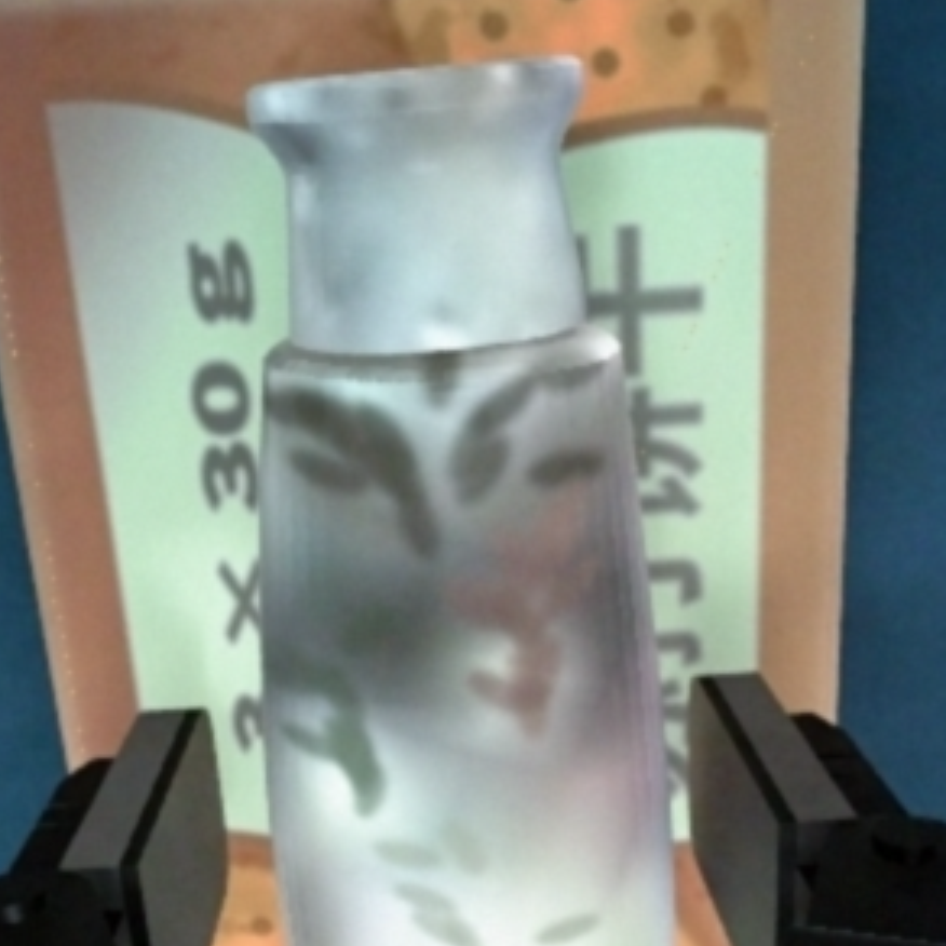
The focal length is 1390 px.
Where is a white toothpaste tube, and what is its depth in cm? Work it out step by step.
Pixel: (442, 753)
Opposite edges: (262, 738), (663, 713)
Size in the image = sqrt((663 - 262)^2 + (738 - 713)^2) = 402 px
Real size ≈ 4.0 cm
Distance = focal length * real size / size in the image = 1390 * 4.0 / 402 = 13.8 cm
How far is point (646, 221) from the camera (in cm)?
14.0
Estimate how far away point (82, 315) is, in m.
0.141
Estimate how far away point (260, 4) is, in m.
0.132
